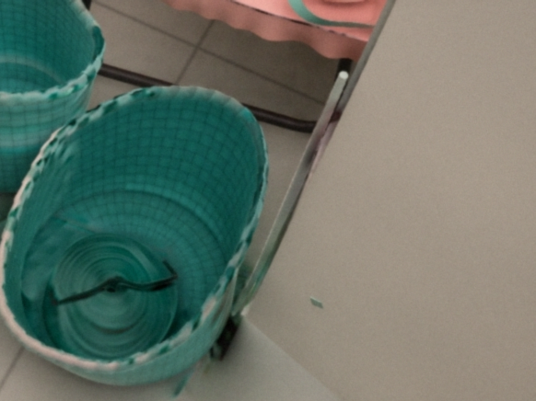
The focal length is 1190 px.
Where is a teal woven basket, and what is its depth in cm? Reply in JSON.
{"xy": [194, 174], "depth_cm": 151.7}
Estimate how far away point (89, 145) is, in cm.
145.4
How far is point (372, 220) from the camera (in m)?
1.165
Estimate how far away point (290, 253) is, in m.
1.317
